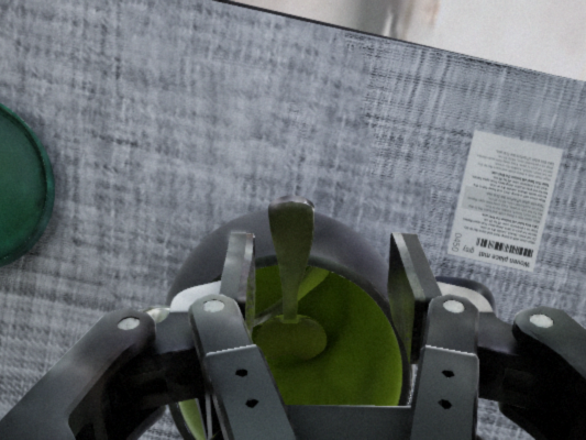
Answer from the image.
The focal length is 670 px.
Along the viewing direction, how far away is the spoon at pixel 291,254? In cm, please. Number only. 21.5
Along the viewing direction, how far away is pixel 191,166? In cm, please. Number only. 33.4
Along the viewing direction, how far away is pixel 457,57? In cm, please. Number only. 33.0
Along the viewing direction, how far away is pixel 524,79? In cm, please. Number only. 33.2
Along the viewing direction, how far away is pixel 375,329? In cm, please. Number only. 31.9
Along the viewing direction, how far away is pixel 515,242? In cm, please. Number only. 34.1
